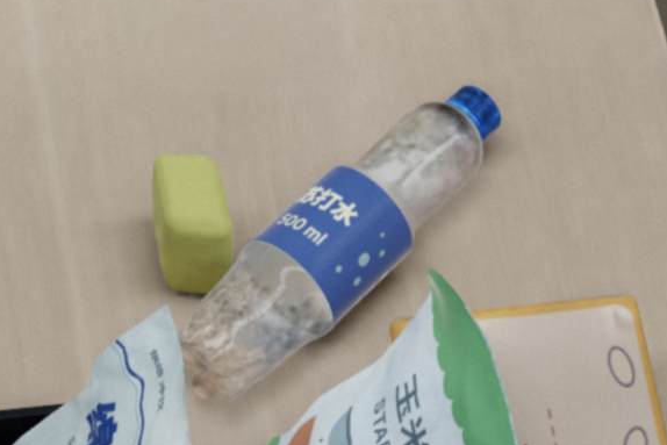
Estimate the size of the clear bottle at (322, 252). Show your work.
Physical size ≈ 20.6 cm
Opposite edges: (192, 382), (463, 112)
Size in the image = sqrt((463 - 192)^2 + (382 - 112)^2) = 383 px
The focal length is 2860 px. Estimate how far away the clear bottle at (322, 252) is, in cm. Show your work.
Depth = focal length * physical size / size in the image = 2860 * 20.6 / 383 = 153.8 cm
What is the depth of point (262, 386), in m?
1.49
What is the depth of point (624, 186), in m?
1.56
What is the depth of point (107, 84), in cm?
157.6
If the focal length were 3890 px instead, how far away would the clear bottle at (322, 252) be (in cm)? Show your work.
Depth = focal length * physical size / size in the image = 3890 * 20.6 / 383 = 209.2 cm
